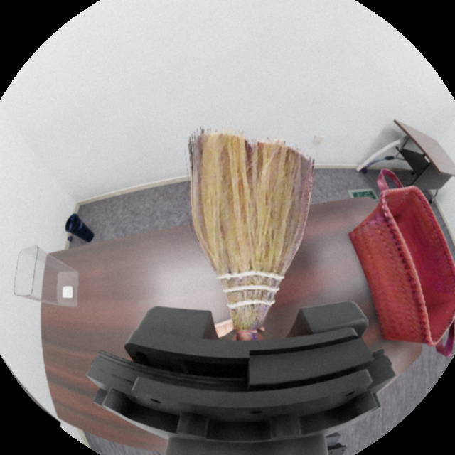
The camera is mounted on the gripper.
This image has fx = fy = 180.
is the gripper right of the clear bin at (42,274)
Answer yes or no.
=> Yes
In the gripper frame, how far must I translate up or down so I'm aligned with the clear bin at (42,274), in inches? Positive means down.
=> 1.6
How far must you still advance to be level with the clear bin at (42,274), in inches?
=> 2.5
